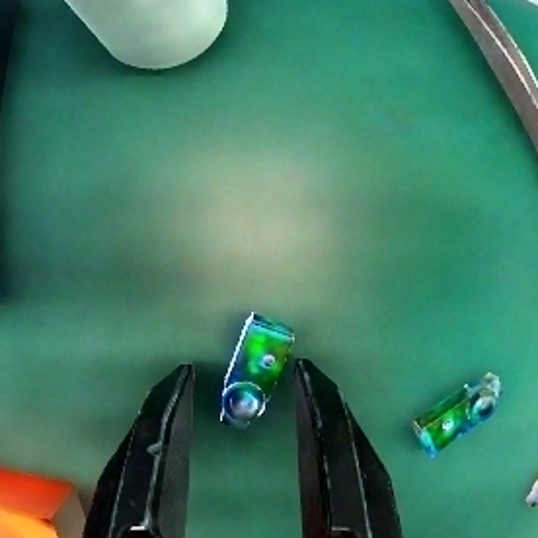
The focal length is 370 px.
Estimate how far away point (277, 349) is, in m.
0.10
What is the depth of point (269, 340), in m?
0.10
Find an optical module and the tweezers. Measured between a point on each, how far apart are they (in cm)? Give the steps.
Optical module: at (268, 344), depth ≈ 9.5 cm
Tweezers: at (488, 34), depth ≈ 6.9 cm
Difference in the image plane ≈ 11.2 cm
Depth difference = 9.5 - 6.9 = 2.6 cm
Distance = √(difference in the image plane² + depth difference²) = √(11.2² + 2.6²) = 11.5 cm
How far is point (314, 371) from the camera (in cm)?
8.9
